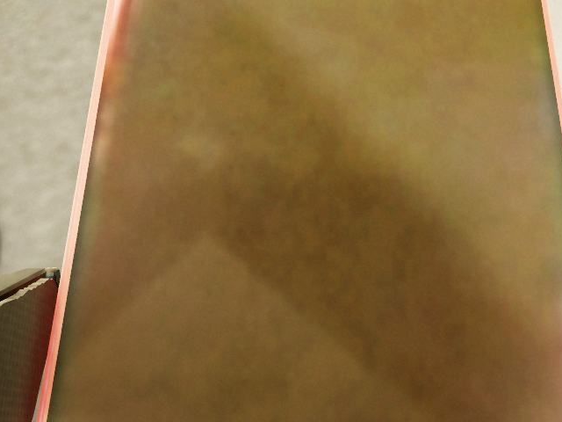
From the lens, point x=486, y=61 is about five inches away.
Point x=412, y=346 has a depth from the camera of four inches.
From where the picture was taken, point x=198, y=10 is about five inches away.
